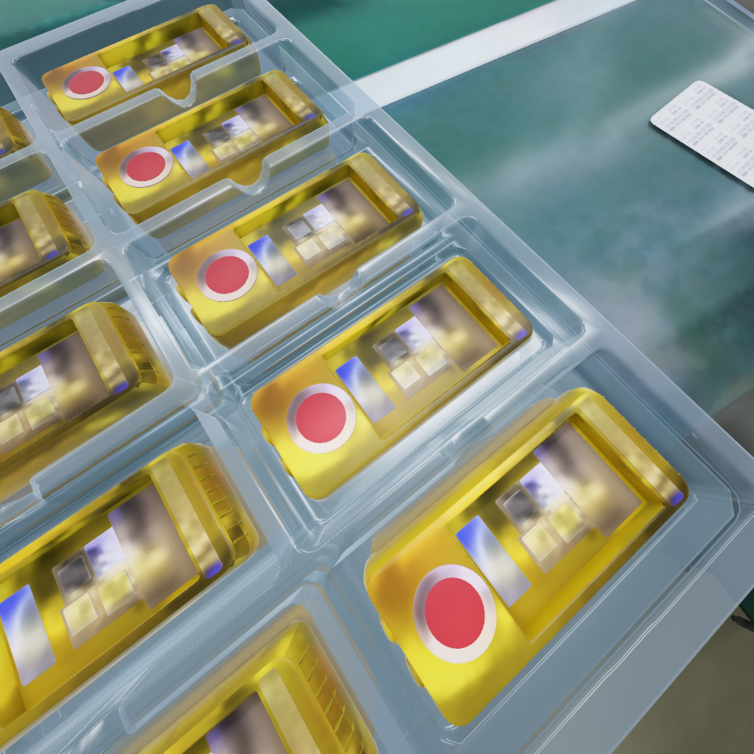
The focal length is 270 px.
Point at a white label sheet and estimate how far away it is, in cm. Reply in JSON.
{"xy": [749, 180], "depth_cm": 26.0}
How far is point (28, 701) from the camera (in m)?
0.10
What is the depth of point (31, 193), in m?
0.16
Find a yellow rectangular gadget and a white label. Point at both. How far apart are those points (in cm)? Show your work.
Yellow rectangular gadget: pixel (73, 590), depth ≈ 11.3 cm
White label: pixel (727, 106), depth ≈ 28.5 cm
Difference across the image ≈ 62.7 cm
Depth difference = 28.5 − 11.3 = 17.2 cm
Straight-line distance = √(difference across the image² + depth difference²) = √(62.7² + 17.2²) = 65.0 cm
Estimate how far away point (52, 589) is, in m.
0.11
